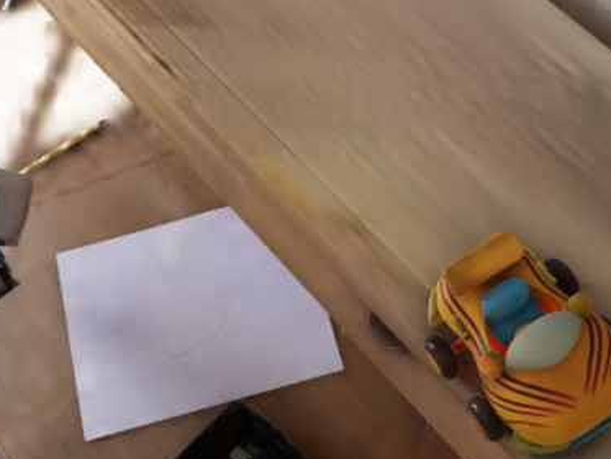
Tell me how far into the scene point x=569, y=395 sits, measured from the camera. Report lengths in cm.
54.9
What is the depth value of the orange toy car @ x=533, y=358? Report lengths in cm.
54.7
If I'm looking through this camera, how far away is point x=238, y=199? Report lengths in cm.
74.1
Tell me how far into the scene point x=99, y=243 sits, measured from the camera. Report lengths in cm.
114.2
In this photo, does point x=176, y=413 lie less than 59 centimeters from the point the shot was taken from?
No.
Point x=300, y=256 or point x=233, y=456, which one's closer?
point x=300, y=256
